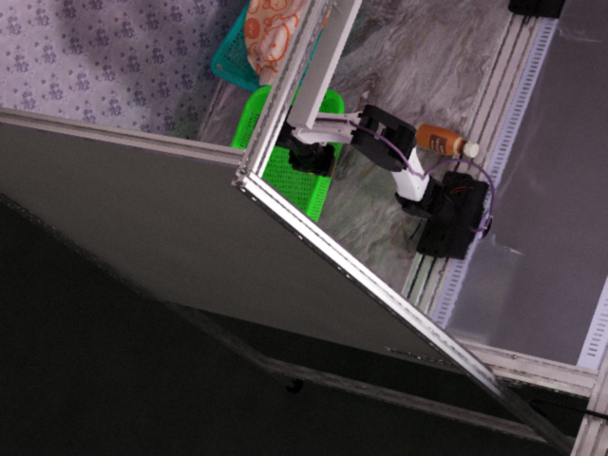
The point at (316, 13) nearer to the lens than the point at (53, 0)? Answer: Yes
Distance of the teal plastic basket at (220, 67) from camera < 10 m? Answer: Yes
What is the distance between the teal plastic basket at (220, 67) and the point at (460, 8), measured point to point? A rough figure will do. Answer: About 0.6 m, straight-line.
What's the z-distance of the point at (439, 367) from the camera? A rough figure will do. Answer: Maybe 3.8 m.
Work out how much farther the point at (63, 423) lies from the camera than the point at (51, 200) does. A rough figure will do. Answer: The point at (63, 423) is farther by 1.5 m.
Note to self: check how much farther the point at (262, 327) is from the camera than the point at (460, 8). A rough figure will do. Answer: Around 0.9 m deeper.
